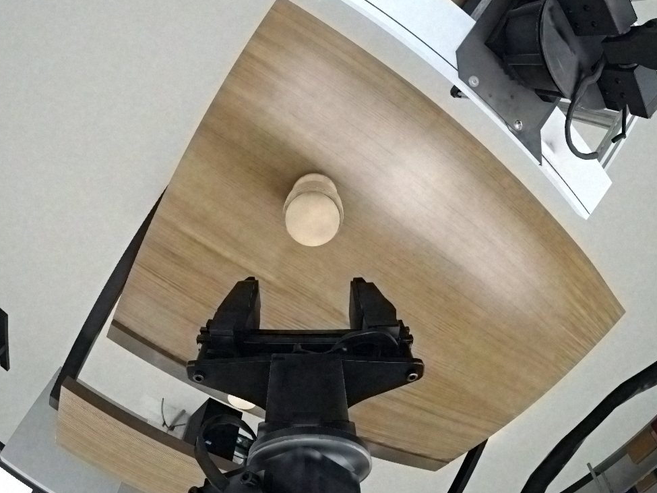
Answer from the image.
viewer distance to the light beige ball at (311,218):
241 mm
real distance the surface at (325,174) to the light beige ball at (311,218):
79 mm
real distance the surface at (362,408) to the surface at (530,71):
450 mm
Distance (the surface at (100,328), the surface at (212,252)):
174 mm
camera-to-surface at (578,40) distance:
175 mm
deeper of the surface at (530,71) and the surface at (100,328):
the surface at (100,328)
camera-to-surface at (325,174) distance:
305 mm
